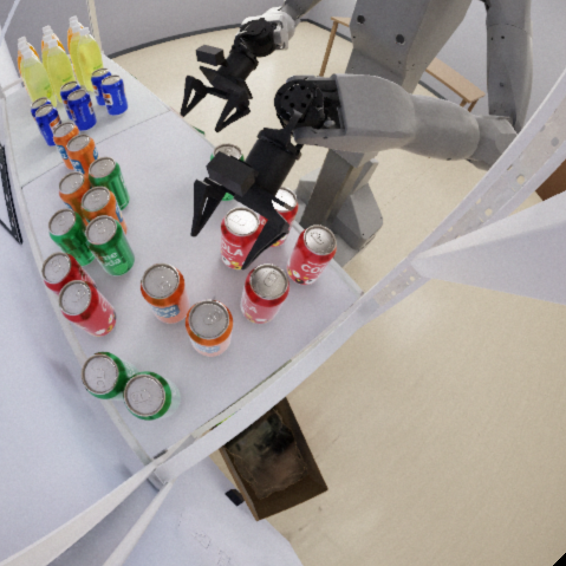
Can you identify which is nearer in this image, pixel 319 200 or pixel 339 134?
pixel 339 134

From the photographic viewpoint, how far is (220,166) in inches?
10.41

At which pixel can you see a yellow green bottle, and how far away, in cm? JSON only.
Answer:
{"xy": [62, 66], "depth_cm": 53.1}

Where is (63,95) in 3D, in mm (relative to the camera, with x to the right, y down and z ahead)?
(-592, -517, 531)

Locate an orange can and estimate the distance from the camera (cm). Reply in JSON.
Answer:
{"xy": [164, 297], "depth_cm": 37.4}

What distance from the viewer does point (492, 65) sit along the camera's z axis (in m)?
0.397

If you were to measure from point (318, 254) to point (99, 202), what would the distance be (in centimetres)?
37.2

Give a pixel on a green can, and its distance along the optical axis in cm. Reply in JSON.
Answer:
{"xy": [143, 385], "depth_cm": 32.6}

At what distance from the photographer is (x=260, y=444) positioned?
113.0 centimetres

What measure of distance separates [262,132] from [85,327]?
1.228 ft

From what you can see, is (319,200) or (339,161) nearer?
(339,161)

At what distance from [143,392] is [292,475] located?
1.090 m

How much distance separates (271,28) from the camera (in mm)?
407

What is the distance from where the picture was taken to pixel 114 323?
1.424 feet

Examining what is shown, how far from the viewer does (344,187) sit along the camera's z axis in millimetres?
1120

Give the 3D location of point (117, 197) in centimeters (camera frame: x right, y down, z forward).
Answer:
(-31.9, -16.4, 49.4)

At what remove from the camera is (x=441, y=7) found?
1.418 feet

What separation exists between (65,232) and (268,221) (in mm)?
333

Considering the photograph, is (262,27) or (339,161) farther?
(339,161)

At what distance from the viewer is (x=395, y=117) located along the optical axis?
328 mm

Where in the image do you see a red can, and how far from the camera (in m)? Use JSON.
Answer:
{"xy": [264, 300], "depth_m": 0.409}
